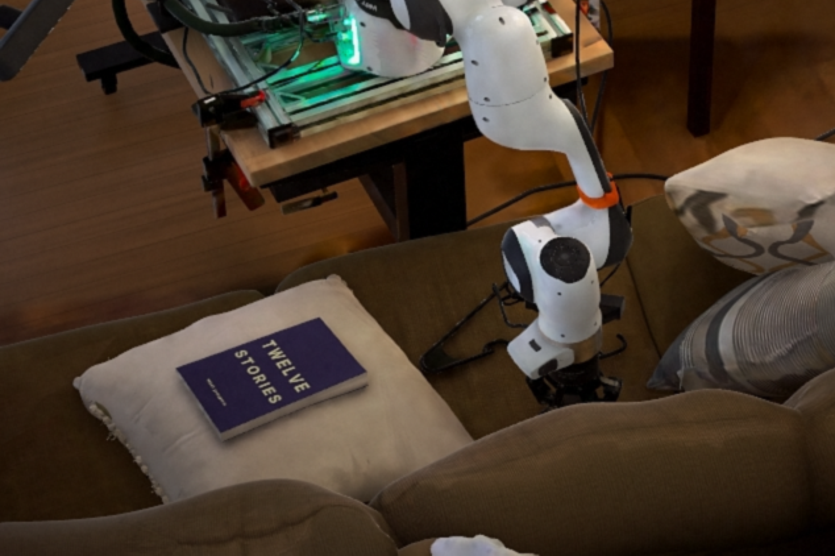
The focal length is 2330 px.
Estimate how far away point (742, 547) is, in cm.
293.3
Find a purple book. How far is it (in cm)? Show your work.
Position in the image: (233, 395)
Opposite edges: (197, 405), (346, 348)
Size in the image = √((346 − 197)² + (405 − 348)²) = 160 px
Physical size ≈ 23.0 cm
Distance from the camera = focal length × physical size / size in the image = 2330 × 23.0 / 160 = 334.9 cm
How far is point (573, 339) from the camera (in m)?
3.184
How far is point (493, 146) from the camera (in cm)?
456.1
